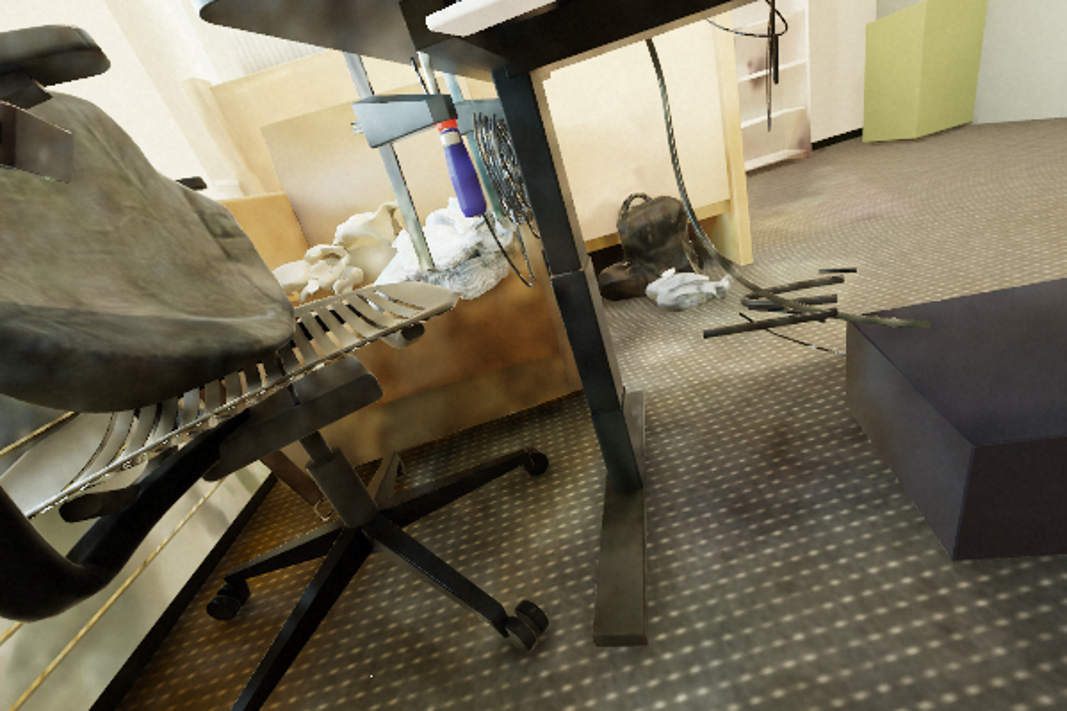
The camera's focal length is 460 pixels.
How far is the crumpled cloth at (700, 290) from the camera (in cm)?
153.7
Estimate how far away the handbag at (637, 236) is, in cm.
155.4
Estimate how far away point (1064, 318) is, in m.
0.611
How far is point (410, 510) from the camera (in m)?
0.748
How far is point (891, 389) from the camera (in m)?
0.640
